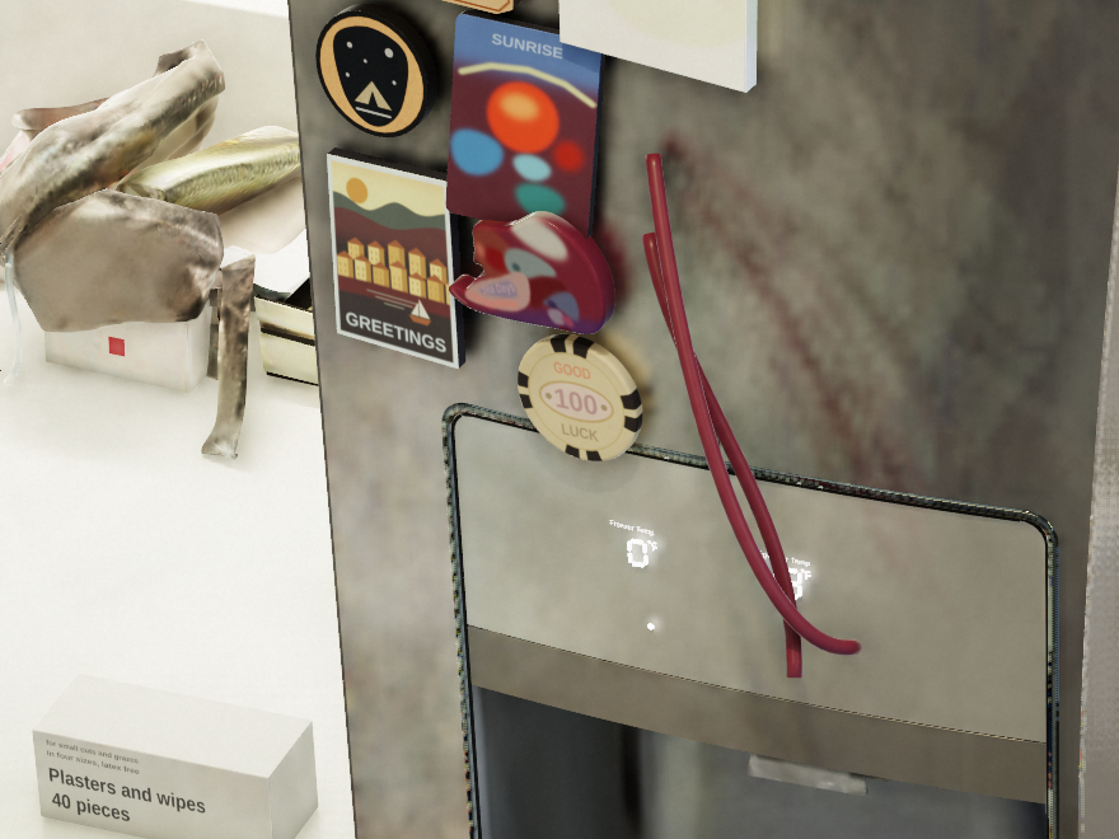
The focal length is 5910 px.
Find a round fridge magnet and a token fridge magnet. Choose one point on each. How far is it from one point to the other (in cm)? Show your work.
Round fridge magnet: at (396, 83), depth ≈ 254.7 cm
Token fridge magnet: at (580, 401), depth ≈ 258.9 cm
Gap across the image ≈ 15.6 cm
Depth gap = 258.9 − 254.7 = 4.2 cm
Distance = √(gap across the image² + depth gap²) = √(15.6² + 4.2²) = 16.2 cm
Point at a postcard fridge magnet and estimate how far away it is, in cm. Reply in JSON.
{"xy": [383, 216], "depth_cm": 259.0}
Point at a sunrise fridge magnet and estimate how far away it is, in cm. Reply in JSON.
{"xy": [511, 118], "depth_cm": 252.8}
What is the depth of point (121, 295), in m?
3.347
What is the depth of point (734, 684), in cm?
264.8
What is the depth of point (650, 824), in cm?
290.5
